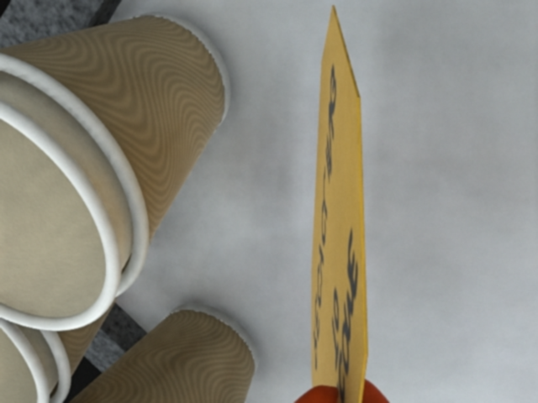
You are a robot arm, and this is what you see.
lateral move to align with the beige paper cup located at column 143, row 102 (centimetres; use signs: + is right) ... -4
the beige paper cup located at column 143, row 102 offset from the fingertips along pointing direction (centimetres) ... 7
